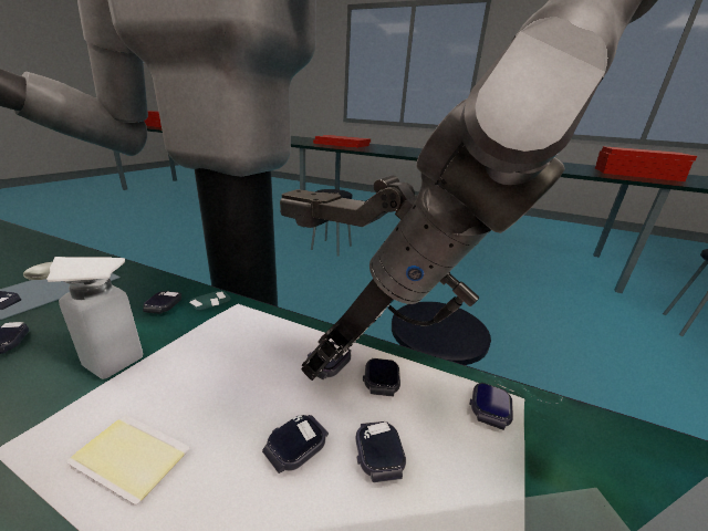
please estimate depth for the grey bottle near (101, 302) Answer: 34.6cm
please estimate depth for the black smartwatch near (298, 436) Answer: 30.2cm
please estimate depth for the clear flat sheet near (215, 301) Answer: 52.4cm
